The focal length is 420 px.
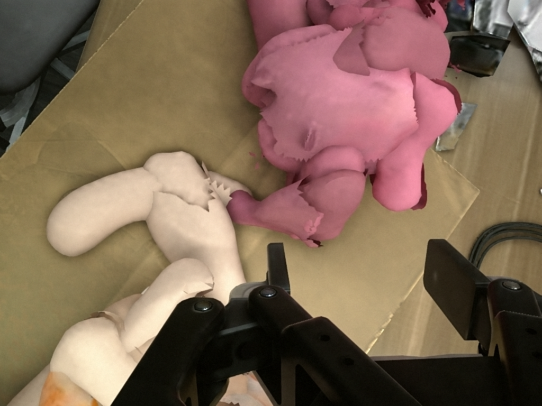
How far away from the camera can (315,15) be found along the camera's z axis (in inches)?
12.14

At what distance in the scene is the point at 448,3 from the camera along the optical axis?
2.172 feet

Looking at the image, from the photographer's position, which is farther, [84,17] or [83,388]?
[84,17]

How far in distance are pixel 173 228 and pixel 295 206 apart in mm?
99

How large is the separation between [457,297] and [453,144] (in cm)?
59.1

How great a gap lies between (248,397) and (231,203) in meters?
0.14

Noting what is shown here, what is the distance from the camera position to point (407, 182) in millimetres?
298

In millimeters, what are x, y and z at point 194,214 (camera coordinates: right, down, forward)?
(-58, 9, 319)

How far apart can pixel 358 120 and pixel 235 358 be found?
0.20m

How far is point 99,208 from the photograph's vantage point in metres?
0.32

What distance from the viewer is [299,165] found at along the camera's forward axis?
1.019ft

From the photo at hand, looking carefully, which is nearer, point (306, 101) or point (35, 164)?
point (306, 101)

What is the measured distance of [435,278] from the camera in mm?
159

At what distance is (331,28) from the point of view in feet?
0.93

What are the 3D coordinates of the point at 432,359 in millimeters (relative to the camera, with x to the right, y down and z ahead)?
(37, 36, 97)

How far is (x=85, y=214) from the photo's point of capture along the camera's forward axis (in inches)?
12.30
